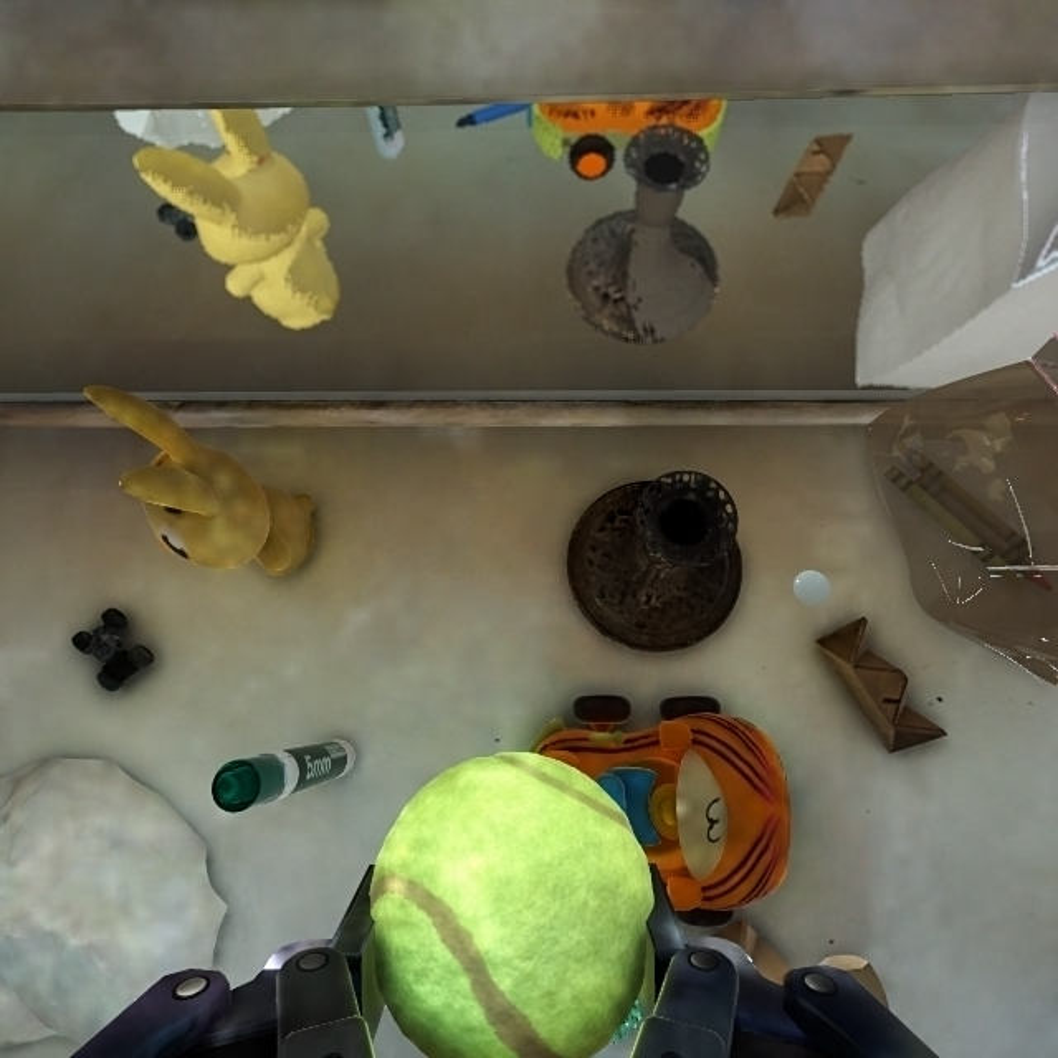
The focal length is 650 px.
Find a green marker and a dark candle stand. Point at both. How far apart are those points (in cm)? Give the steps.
Green marker: at (300, 776), depth ≈ 25.2 cm
Dark candle stand: at (643, 561), depth ≈ 31.9 cm
Gap in the image plane ≈ 16.6 cm
Depth gap = 31.9 - 25.2 = 6.7 cm
Straight-line distance = √(gap in the image plane² + depth gap²) = √(16.6² + 6.7²) = 17.9 cm
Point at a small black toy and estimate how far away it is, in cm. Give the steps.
Position in the image: (109, 643)
Edge pixels: (95, 627), (131, 675)
Size in pixels = √((131 - 95)² + (675 - 627)²) = 60 px
Actual size ≈ 3.3 cm
Depth = focal length · actual size / size in pixels = 650 · 3.3 / 60 = 35.8 cm
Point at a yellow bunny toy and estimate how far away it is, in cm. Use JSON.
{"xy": [182, 493], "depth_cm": 24.1}
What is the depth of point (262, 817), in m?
0.324
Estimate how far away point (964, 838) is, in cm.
31.3
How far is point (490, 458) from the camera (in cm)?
37.3
